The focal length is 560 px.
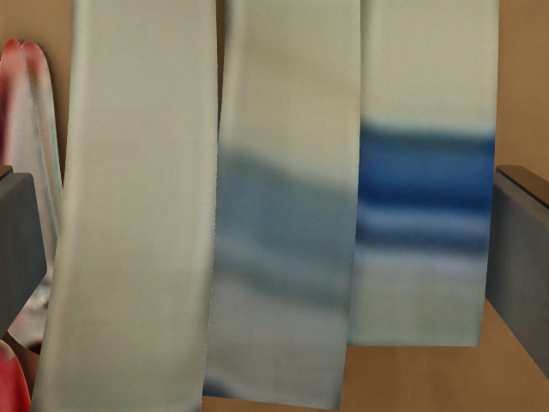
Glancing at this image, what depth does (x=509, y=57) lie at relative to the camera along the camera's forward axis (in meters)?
0.156

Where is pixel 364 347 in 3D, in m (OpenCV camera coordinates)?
(0.025, 0.039, 0.154)

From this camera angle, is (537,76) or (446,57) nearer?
(446,57)

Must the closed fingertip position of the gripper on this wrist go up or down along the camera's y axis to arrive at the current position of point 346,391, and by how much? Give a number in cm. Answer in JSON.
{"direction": "down", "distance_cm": 4.9}

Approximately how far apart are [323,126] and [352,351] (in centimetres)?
9.2

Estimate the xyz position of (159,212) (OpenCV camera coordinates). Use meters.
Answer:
(-0.016, 0.001, 0.076)

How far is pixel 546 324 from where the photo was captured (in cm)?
6.8

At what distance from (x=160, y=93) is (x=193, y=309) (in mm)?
31

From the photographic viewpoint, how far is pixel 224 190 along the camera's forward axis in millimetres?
78

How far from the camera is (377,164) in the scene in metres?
0.080

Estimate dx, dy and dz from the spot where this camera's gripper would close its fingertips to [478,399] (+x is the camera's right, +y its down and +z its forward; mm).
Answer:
(59, 51, 66)

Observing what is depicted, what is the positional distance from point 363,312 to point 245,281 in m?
0.017

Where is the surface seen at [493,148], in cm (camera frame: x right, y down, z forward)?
(3.2, -0.8, 8.1)

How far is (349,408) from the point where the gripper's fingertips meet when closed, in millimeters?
86

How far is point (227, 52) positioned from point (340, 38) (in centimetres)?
1.6

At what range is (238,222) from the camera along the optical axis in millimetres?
77

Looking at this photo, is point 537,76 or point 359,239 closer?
point 359,239

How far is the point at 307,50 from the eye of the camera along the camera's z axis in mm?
81

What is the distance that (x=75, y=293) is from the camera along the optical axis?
0.074m

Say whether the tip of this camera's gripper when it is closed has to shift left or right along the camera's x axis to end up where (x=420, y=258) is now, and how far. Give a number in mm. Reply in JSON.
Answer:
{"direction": "right", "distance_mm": 23}

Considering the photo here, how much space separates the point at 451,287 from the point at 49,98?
0.114m

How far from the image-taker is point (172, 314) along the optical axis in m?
0.075

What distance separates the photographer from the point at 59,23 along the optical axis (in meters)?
0.150

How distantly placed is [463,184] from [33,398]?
65 mm

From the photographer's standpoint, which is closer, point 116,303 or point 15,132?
point 116,303
